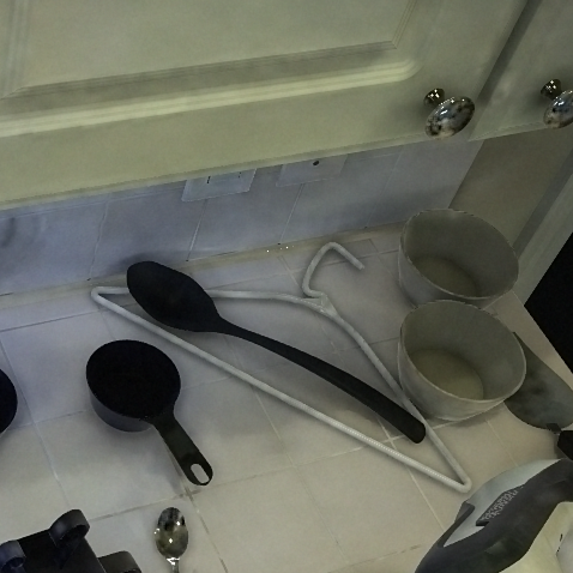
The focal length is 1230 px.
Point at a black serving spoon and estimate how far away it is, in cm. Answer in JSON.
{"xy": [191, 306], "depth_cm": 125.9}
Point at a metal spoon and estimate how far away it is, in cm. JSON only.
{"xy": [173, 540], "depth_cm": 109.2}
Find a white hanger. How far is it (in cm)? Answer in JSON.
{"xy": [327, 309], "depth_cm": 129.1}
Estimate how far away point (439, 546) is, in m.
0.626
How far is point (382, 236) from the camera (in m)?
1.387
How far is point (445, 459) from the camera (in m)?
1.207
